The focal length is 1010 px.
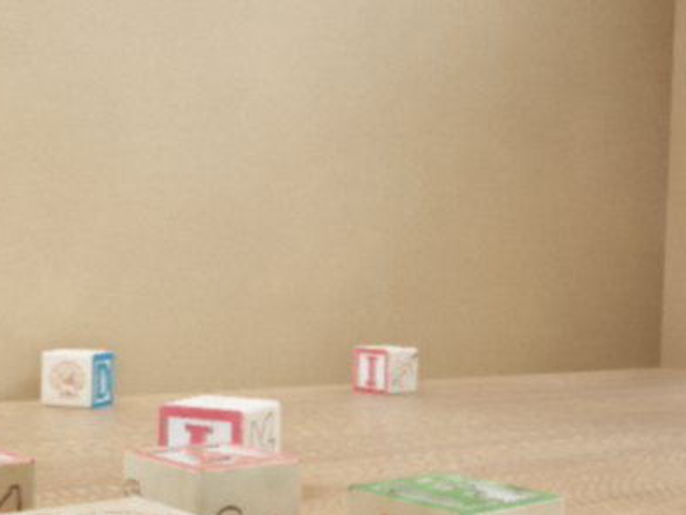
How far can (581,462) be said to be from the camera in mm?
417

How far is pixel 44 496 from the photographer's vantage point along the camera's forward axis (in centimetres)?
30.8

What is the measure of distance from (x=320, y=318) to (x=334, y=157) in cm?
11.4

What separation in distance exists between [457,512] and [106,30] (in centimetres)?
49.0

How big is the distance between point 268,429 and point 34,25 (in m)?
0.343

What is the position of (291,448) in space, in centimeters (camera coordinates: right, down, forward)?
(-2.2, 8.1, 42.3)

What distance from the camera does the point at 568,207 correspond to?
0.908 m

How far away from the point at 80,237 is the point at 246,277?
4.93 inches

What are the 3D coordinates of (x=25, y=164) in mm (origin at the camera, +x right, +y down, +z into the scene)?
(-180, -53, 562)

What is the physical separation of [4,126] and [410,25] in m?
0.342

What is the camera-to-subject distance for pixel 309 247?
706 millimetres

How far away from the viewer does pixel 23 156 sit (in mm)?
561

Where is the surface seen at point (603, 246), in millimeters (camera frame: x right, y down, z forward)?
(233, -9, 943)

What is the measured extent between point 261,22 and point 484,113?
0.753 feet

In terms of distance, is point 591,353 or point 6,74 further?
point 591,353

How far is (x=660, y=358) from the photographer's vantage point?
100.3cm

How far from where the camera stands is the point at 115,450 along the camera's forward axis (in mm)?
400

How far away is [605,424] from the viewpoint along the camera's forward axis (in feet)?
1.795

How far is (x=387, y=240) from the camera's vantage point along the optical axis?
757mm
